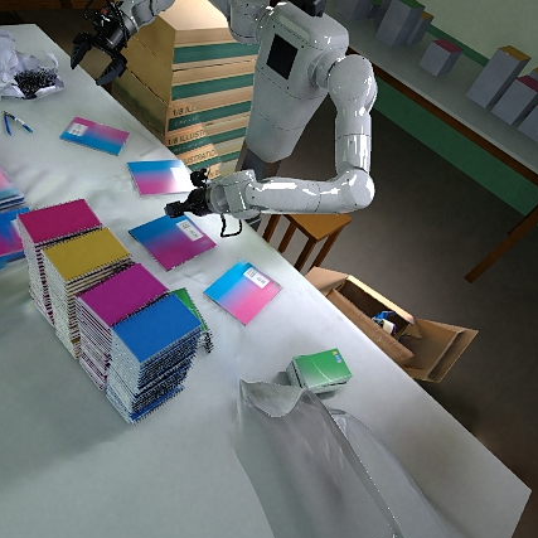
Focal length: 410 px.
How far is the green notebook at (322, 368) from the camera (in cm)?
105.1
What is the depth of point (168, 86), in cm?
154.3
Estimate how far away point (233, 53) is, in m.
1.619
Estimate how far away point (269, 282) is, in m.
1.213
